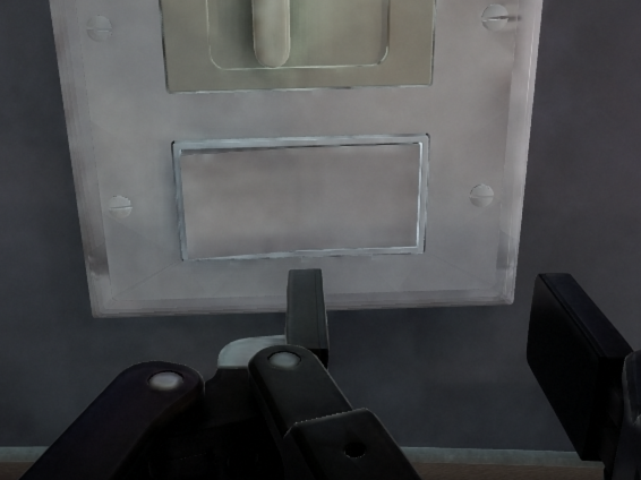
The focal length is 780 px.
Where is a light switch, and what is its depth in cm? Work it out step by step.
Position in the image: (225, 196)
Opposite edges: (183, 204), (417, 197)
Size in pixels = √((417 - 183)² + (204 - 197)²) = 234 px
Actual size ≈ 6.2 cm
Distance = focal length · actual size / size in pixels = 780 · 6.2 / 234 = 20.7 cm
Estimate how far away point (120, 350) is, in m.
0.23
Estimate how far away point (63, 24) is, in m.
0.19
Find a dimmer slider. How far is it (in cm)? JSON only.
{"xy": [278, 43], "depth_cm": 18.5}
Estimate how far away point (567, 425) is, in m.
0.15
